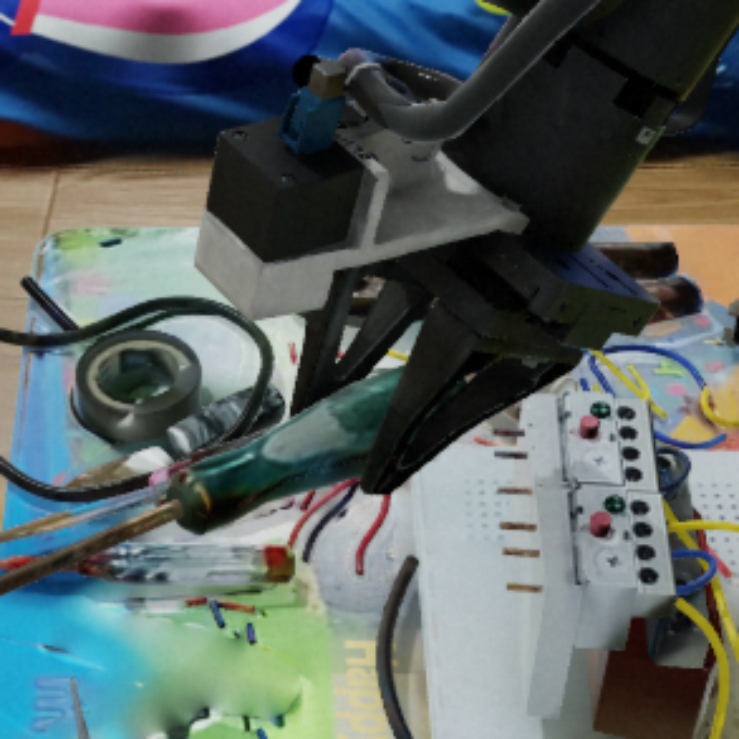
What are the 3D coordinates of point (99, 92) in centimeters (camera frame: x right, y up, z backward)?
(-20.7, 21.2, -138.7)

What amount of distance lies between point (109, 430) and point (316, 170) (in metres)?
0.32

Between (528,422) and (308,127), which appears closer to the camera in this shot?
(308,127)

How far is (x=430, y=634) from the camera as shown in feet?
2.25

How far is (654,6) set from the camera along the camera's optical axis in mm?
514

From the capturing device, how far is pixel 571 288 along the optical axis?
51.8 cm

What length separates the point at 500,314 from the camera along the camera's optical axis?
1.734ft

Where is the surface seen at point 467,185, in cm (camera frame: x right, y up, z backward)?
(2.8, 5.3, -52.5)

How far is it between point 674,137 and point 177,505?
3.077 ft

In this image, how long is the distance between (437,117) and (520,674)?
0.29m

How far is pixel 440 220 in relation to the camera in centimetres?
51.1

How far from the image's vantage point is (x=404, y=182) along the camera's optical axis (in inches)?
20.42

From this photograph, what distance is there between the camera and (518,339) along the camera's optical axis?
0.55 metres

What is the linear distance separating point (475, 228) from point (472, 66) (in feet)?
2.93

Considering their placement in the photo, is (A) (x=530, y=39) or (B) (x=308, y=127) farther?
(B) (x=308, y=127)

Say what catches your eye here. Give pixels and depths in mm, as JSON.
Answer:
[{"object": "black tape roll", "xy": [122, 344], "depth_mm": 794}]

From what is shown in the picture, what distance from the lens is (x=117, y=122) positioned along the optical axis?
4.548 feet

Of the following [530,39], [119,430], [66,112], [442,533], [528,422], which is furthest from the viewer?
[66,112]
